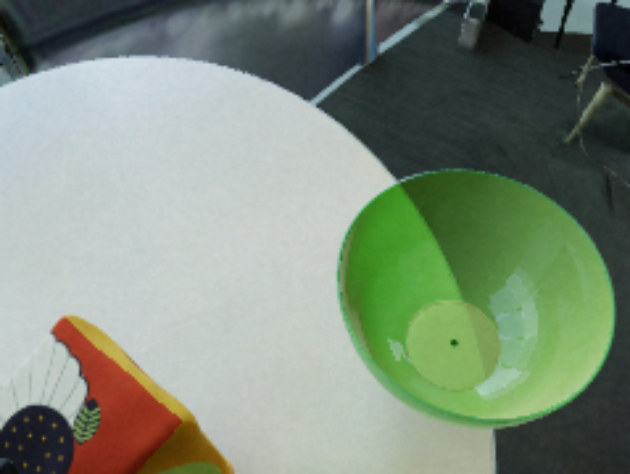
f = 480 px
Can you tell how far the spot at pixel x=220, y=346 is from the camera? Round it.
Approximately 12 inches.

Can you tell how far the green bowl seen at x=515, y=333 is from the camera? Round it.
Approximately 12 inches.

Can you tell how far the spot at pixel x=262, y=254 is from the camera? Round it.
Approximately 14 inches.

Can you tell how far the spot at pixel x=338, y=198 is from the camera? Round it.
Approximately 15 inches.

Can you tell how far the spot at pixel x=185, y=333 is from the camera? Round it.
Approximately 13 inches.

